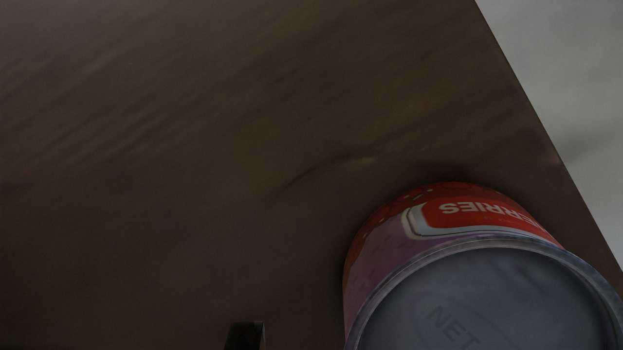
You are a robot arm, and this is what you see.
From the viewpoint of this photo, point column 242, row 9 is 7.8 inches away.
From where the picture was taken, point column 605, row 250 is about 8.4 inches away.
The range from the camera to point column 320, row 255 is 8.5 inches.
